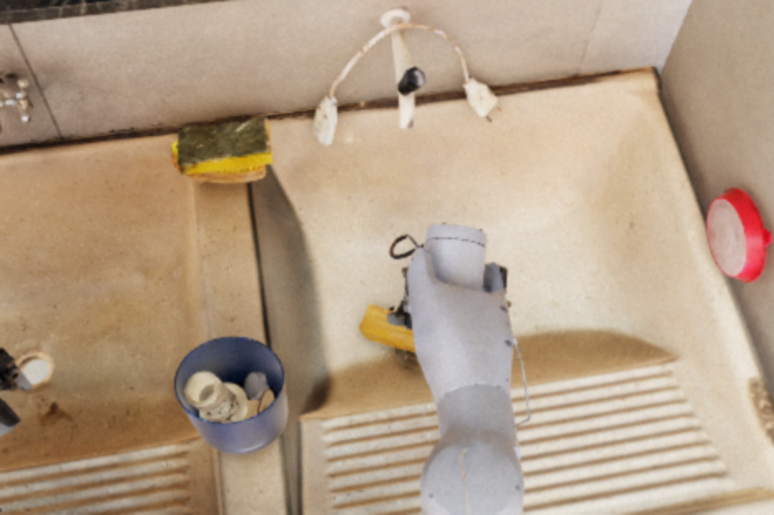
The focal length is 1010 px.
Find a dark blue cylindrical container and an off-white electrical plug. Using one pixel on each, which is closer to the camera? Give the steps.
Dark blue cylindrical container: pixel (249, 436), depth ≈ 108.7 cm
Off-white electrical plug: pixel (324, 133), depth ≈ 133.5 cm
Depths: 108.7 < 133.5
Closer to the camera: dark blue cylindrical container
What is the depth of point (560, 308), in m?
1.55
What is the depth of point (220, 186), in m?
1.33
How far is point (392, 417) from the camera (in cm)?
128.4
